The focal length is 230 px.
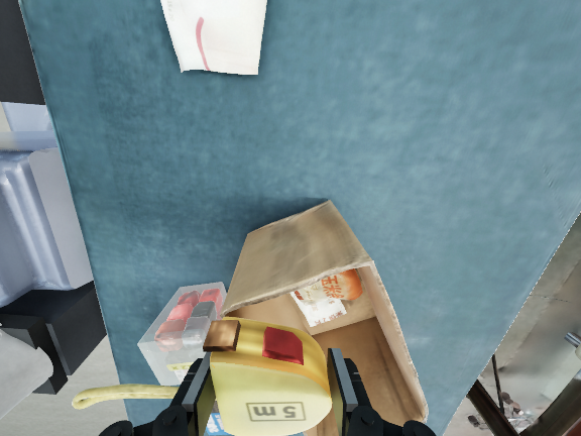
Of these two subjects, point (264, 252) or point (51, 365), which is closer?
point (264, 252)

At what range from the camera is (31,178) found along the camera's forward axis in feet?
1.176

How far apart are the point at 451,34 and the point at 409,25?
4.8cm

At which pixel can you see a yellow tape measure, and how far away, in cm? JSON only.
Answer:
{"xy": [251, 357], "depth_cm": 11.7}

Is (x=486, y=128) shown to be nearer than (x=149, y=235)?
Yes

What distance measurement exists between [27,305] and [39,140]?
321 mm

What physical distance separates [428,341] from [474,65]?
1.413ft

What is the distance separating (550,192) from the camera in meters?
0.318

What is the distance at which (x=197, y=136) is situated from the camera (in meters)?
0.285

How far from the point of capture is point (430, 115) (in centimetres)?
28.0

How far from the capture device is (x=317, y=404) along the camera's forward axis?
12.7cm

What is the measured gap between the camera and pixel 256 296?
18.5cm

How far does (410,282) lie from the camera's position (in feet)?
1.220

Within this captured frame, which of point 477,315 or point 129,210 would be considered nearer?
point 129,210

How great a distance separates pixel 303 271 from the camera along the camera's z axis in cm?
19.1

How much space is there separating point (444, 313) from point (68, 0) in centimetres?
64.9

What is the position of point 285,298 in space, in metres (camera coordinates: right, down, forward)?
(-0.008, 0.128, 0.363)

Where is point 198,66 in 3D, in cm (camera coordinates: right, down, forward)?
(-9.8, -16.0, 24.0)
